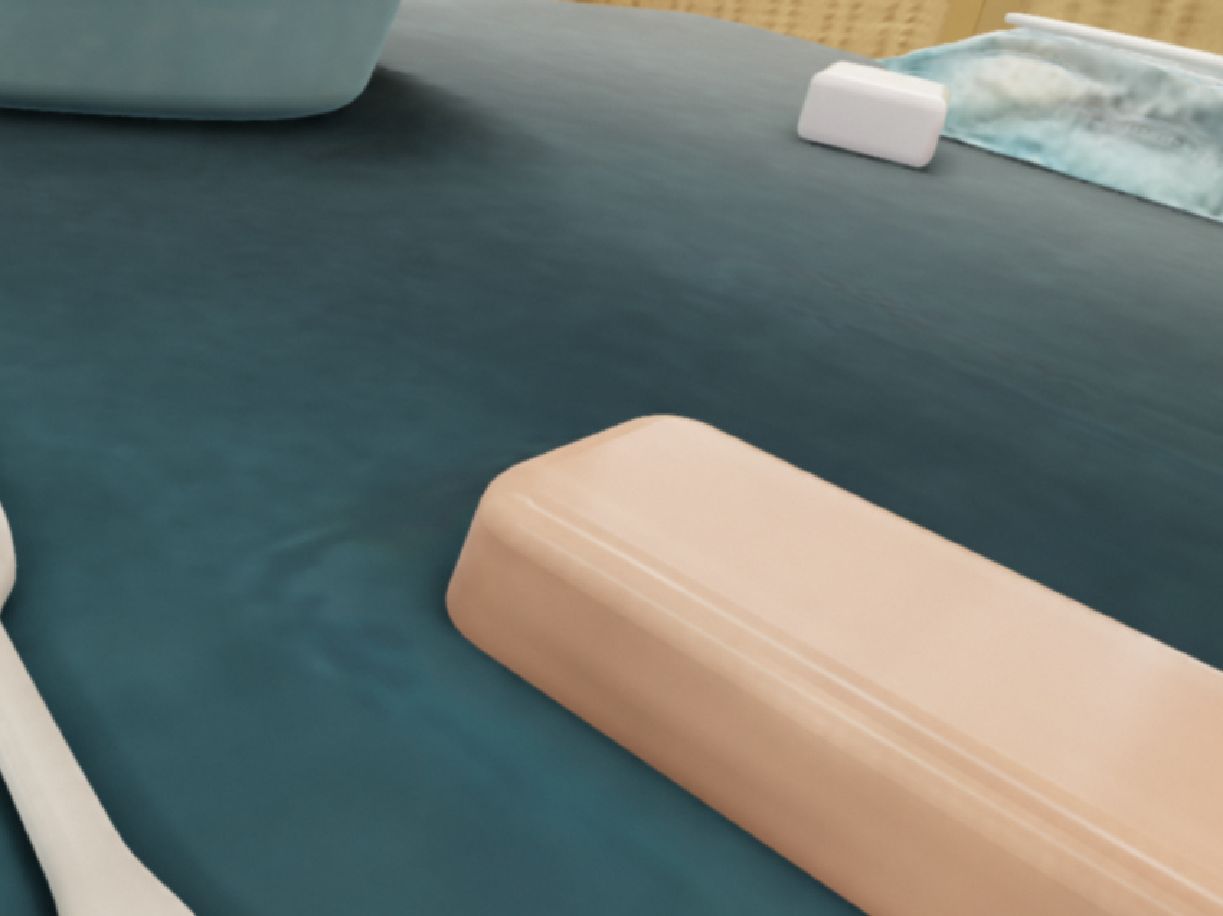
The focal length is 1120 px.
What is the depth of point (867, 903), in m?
0.096
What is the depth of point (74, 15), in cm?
25.1
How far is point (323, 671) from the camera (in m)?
0.111
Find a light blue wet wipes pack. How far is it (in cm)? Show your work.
Location: (1055, 87)
Edges: (1116, 190), (1150, 40)
Span in the image = √((1150 − 1116)² + (190 − 40)²) = 154 px
Actual span ≈ 6.5 cm
Distance = focal length × actual span / span in the image = 1120 × 6.5 / 154 = 47.3 cm
